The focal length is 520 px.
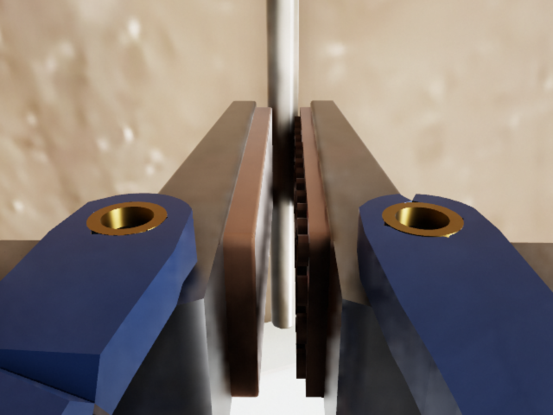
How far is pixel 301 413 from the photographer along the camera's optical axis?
14.3 cm

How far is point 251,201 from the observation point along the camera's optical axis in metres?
0.057

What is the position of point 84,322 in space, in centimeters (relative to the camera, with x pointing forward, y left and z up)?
(2.8, 1.0, -0.6)

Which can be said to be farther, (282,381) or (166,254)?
(282,381)

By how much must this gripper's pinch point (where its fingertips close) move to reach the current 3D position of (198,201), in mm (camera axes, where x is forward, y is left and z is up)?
(-45, 9, -8)

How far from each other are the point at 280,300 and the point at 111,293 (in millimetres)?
83

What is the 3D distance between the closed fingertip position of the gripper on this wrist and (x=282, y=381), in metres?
0.067

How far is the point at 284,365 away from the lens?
13.7cm

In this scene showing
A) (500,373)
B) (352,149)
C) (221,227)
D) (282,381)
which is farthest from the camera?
(282,381)

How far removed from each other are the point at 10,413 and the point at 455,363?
0.066ft

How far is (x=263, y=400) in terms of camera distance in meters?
0.139

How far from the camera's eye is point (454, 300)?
30 millimetres

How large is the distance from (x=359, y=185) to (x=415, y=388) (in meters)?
0.033

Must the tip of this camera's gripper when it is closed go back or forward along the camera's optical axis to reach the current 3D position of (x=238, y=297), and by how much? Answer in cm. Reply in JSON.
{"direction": "back", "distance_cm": 4.8}

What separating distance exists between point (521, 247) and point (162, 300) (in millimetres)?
31

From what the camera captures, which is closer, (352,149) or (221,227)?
(221,227)

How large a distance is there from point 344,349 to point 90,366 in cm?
2.0

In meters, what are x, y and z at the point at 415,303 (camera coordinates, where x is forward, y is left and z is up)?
(0.029, -0.008, -0.005)

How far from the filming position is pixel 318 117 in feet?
0.282

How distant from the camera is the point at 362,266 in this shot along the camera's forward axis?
0.038 m

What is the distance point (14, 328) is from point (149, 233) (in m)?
0.012

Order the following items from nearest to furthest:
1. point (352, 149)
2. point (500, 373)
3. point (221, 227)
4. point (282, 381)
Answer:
point (500, 373) → point (221, 227) → point (352, 149) → point (282, 381)

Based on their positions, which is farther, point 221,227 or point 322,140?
point 322,140

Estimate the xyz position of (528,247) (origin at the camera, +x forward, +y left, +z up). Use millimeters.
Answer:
(45, -22, -3)

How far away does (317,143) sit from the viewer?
0.074 meters

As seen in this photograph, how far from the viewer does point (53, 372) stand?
0.026m
